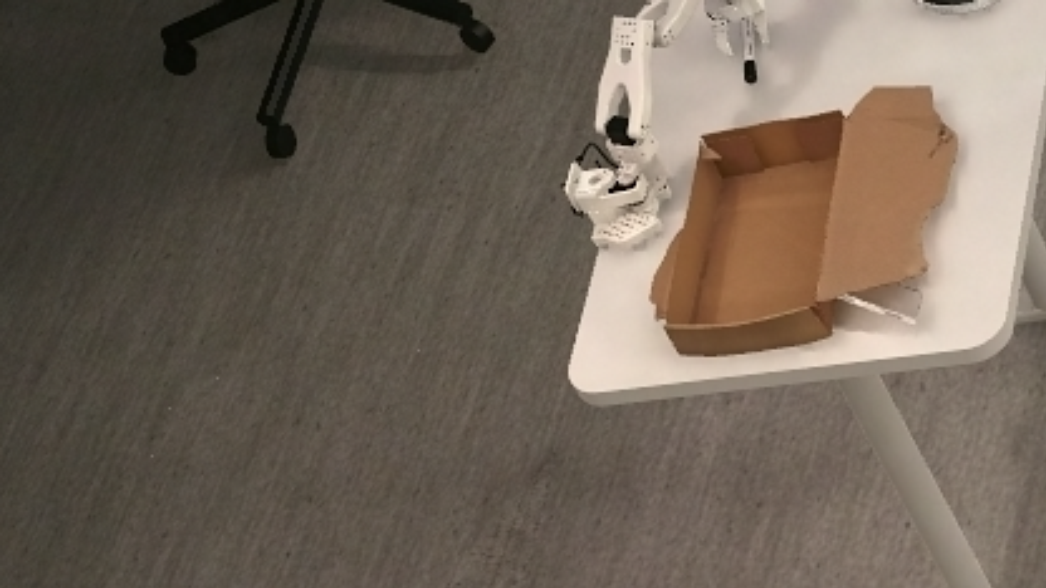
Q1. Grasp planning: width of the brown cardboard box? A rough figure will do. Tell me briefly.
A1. Just about 0.3 metres.

